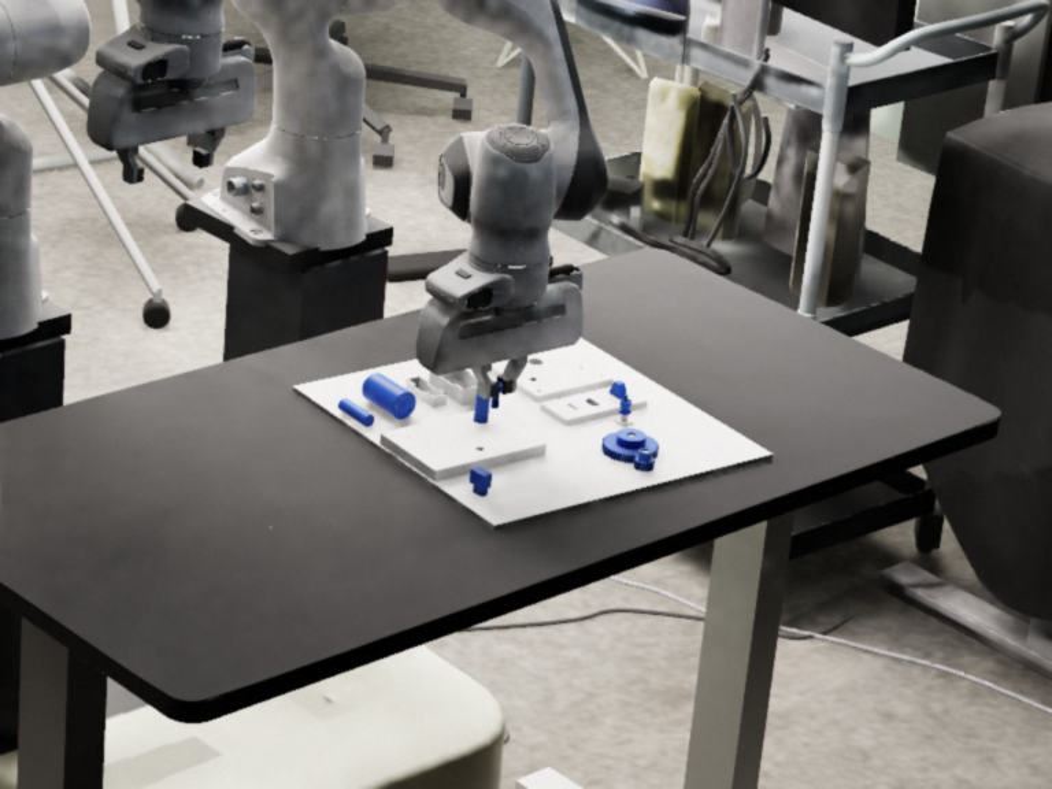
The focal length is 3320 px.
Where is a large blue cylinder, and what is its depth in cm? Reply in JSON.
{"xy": [370, 391], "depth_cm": 367.7}
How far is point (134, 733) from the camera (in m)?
4.006
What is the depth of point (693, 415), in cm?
374.3
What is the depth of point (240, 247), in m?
4.093
